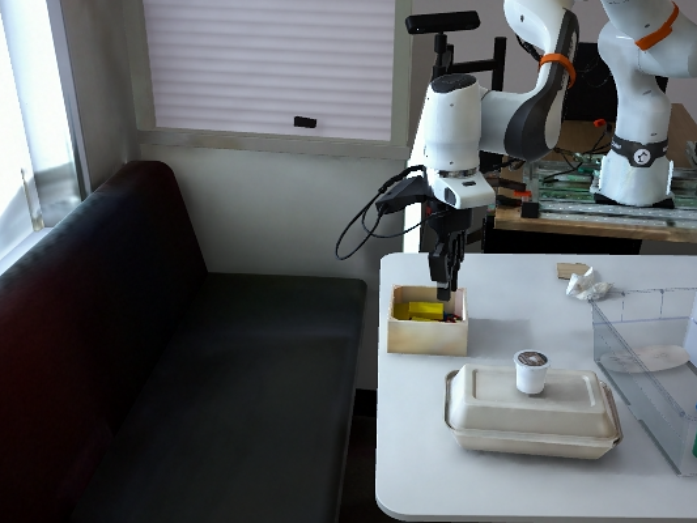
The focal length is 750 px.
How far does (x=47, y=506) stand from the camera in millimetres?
1237

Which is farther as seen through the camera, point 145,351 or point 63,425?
point 145,351

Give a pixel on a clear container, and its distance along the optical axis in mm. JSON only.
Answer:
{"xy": [664, 399], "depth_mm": 948}

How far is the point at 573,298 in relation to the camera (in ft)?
4.643

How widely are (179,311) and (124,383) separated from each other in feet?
1.134

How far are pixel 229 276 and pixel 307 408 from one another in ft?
2.116

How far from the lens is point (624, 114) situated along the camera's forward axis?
5.276 feet

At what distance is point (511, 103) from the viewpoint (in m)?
1.125

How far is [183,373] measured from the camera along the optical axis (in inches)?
65.62

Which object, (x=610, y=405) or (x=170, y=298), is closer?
(x=610, y=405)

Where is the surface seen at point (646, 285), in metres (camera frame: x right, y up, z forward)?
(0.589, -0.048, 1.459)

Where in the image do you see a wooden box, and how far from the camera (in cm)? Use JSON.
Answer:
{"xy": [437, 335], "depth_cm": 122.8}

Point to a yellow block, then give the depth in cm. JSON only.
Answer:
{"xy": [433, 310], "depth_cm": 131.3}

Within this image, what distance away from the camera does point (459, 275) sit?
1509 millimetres

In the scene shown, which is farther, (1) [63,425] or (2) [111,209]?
(2) [111,209]

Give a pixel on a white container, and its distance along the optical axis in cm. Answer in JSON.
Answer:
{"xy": [532, 366], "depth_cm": 99.4}

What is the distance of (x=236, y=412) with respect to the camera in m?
1.539

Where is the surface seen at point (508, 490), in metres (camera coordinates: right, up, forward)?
(0.206, -0.296, 0.959)

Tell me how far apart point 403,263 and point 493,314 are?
26.4cm

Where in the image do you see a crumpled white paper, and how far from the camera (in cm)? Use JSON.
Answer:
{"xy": [587, 284], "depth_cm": 141.4}

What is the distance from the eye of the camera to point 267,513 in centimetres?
128.8

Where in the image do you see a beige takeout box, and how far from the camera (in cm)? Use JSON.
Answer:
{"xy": [557, 428], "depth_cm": 98.3}

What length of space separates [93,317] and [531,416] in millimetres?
888
